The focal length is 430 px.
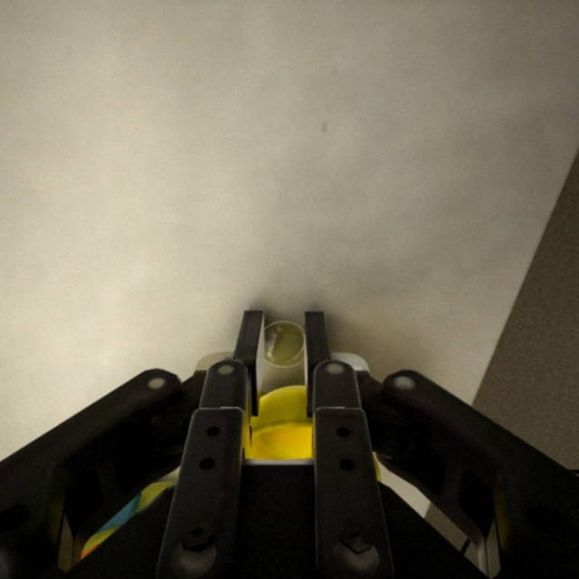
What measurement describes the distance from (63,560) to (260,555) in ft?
0.137

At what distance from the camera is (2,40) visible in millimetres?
129

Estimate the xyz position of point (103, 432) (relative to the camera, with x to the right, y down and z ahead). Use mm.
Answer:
(-43, 33, 99)

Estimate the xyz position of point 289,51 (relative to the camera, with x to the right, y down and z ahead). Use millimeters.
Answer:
(0, -72, 129)

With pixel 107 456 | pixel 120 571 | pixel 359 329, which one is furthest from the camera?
pixel 359 329

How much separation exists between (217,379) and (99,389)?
89 mm

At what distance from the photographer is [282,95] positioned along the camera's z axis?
134mm

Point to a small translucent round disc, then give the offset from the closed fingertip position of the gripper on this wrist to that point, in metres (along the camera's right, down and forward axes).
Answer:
[284,333], offset (0.000, -0.001, -0.006)

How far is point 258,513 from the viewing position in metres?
0.080

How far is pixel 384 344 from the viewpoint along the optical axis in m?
0.170

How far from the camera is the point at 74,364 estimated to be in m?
0.175

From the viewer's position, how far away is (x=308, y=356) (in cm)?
13.2

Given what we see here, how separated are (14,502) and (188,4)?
133 millimetres

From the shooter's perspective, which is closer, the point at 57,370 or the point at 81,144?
the point at 81,144

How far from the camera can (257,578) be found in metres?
0.068

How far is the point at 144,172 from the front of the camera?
0.472ft

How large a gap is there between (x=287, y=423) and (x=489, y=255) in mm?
94

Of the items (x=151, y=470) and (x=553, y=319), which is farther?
(x=553, y=319)
